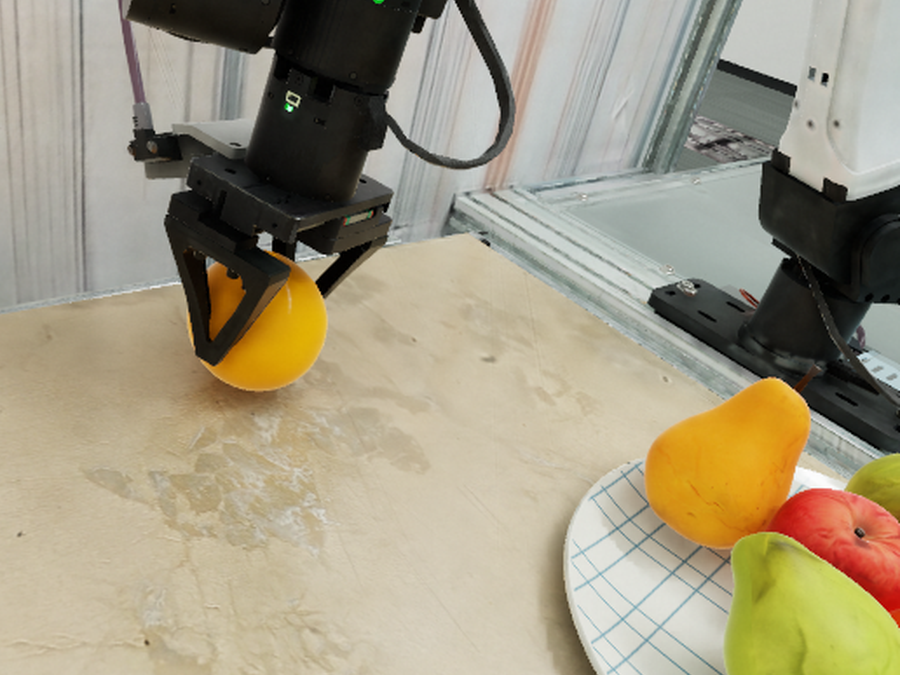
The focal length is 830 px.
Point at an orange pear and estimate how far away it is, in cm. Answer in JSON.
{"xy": [698, 477], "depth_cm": 38.6}
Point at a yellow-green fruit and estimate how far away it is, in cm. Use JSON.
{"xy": [843, 653], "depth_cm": 29.3}
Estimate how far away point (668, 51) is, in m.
0.856
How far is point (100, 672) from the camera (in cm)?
31.1
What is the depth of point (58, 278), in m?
0.585
